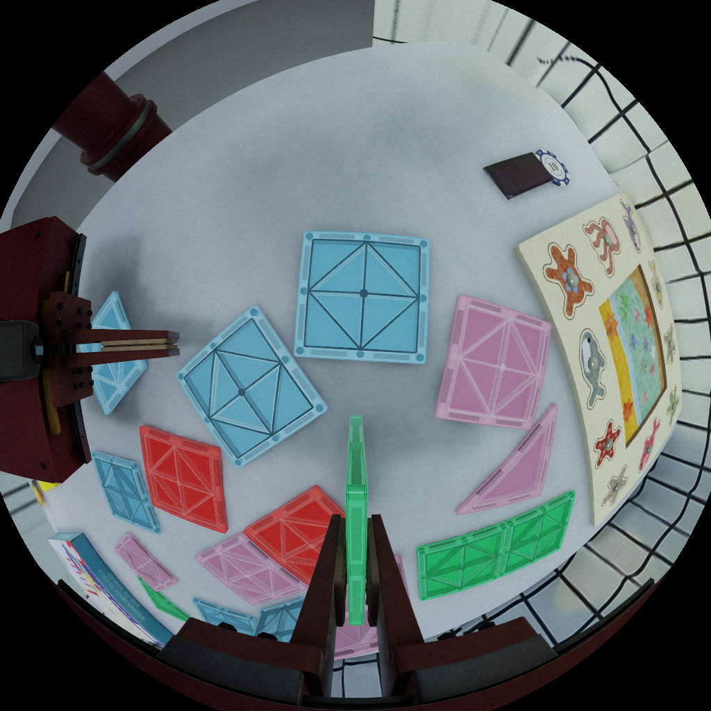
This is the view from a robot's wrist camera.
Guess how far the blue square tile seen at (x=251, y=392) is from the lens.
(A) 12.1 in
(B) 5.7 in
B
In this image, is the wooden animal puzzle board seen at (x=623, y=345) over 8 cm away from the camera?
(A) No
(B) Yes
B
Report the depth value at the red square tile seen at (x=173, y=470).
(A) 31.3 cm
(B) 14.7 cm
B
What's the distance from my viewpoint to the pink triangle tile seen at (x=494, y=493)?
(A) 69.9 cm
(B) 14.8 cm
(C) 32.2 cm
B
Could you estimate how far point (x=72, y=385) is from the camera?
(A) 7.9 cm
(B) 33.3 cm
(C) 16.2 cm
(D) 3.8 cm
A
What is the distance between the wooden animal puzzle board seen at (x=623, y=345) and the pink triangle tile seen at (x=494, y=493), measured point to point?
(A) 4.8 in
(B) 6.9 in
B
